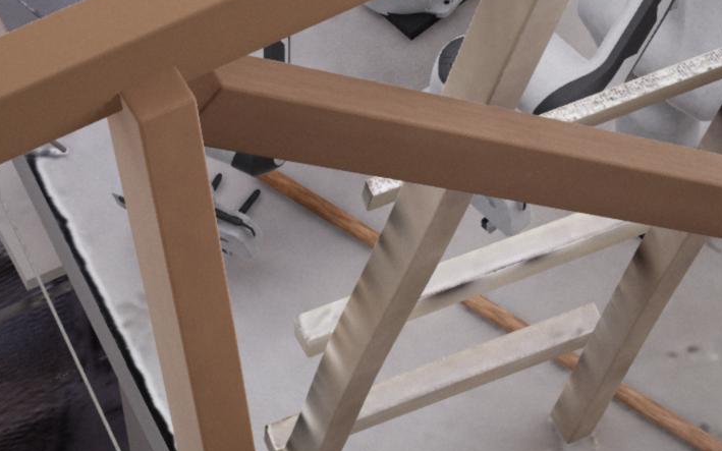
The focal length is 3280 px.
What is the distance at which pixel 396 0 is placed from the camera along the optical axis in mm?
4531

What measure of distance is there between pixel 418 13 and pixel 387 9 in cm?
4.3

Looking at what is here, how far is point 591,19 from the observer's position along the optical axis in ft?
13.457

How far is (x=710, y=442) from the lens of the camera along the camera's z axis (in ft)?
13.591

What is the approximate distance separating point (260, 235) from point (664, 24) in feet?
1.969

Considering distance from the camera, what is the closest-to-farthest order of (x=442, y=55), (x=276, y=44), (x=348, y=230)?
(x=442, y=55) → (x=276, y=44) → (x=348, y=230)

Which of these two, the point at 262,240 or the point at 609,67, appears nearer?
the point at 609,67

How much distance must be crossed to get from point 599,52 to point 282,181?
72.6cm

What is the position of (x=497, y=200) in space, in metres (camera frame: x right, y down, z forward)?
(0.161, -0.030, 3.878)

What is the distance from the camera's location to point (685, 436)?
13.631 ft

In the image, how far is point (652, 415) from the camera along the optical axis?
417.3 cm

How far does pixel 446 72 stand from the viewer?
375.9cm

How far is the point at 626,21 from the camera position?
148.89 inches

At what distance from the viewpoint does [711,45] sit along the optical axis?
4010 millimetres

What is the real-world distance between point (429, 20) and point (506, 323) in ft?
1.669

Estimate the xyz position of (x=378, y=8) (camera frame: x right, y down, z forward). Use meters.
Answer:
(0.024, -0.301, 4.551)

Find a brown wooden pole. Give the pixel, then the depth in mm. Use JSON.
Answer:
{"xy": [635, 400], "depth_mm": 4181}

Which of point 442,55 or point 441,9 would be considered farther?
point 441,9
